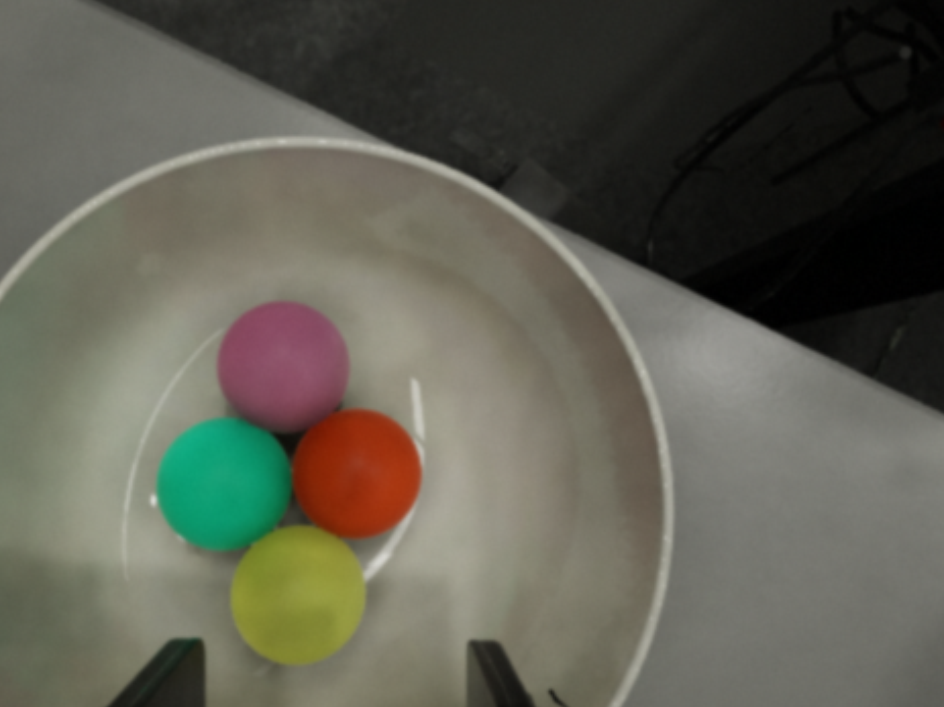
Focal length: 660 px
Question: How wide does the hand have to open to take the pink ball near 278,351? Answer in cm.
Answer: 3.8

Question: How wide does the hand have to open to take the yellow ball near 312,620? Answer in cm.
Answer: 3.8

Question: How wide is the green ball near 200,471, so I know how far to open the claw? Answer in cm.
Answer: 3.8

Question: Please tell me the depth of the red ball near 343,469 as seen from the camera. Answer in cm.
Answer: 18.4

